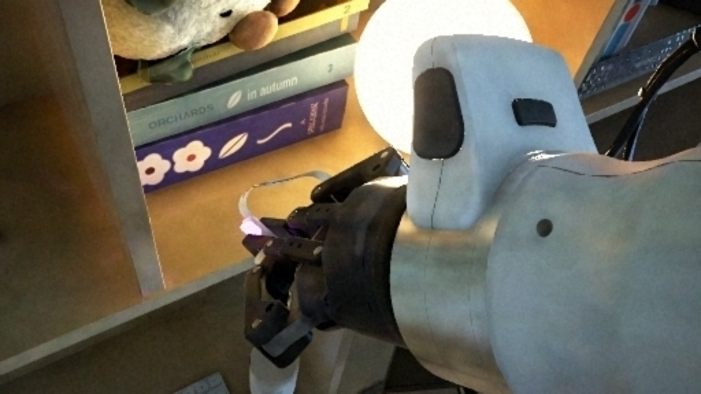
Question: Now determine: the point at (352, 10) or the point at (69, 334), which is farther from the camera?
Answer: point at (352, 10)

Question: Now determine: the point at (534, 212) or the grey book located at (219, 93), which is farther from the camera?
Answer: grey book located at (219, 93)

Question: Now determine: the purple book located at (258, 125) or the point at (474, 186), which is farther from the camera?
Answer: purple book located at (258, 125)

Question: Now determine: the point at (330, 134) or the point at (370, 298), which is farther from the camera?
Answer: point at (330, 134)

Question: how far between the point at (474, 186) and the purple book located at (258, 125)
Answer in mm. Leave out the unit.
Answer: 326

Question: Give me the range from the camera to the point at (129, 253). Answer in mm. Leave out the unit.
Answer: 394

